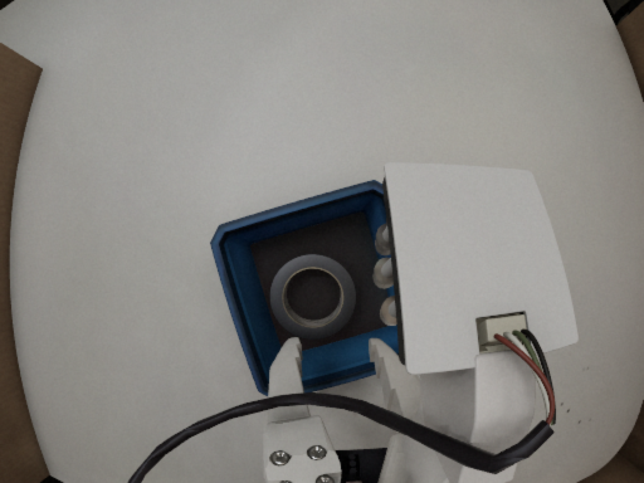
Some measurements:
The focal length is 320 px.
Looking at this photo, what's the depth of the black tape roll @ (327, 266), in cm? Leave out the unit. 21.1
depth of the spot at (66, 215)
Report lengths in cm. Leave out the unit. 23.4
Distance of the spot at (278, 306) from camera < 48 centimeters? yes
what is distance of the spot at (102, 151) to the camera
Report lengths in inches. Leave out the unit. 9.3
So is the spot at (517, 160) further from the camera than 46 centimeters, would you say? no
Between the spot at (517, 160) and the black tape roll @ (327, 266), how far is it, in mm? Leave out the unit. 192
